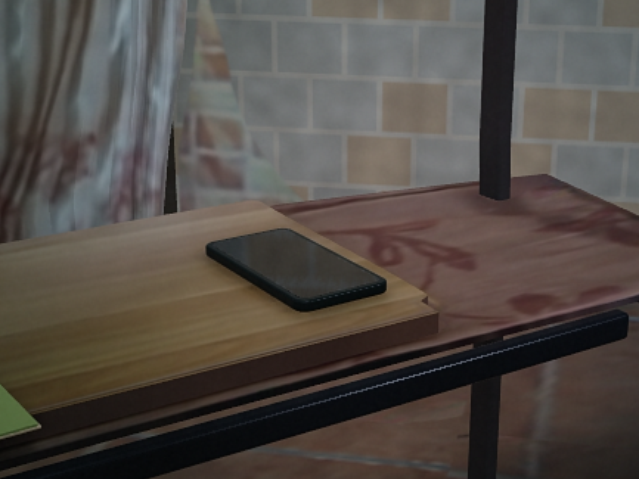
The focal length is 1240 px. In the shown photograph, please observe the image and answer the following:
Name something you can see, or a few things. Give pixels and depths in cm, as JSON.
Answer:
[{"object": "black smartphone", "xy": [325, 274], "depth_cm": 98.2}]

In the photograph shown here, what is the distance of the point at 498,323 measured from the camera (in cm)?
95.5

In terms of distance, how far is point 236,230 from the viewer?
3.664 ft

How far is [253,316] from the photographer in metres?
0.929

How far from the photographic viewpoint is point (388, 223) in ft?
3.899

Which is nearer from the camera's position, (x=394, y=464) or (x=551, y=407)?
(x=394, y=464)

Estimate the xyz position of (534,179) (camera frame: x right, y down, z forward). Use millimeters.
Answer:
(233, -65, 1329)

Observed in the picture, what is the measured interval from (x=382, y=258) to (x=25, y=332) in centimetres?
33.1

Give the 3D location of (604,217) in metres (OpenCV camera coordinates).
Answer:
(0.279, -0.022, 1.203)

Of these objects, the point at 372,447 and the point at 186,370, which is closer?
the point at 186,370

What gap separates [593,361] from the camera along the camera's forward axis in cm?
199.0

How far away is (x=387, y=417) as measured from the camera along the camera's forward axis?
181.5 cm

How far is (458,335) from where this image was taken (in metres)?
0.934

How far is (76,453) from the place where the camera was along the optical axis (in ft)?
5.669

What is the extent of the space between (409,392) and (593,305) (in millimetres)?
192

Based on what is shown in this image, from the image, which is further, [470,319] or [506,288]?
[506,288]

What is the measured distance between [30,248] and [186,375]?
0.300 metres

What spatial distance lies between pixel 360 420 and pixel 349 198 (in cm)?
62.3
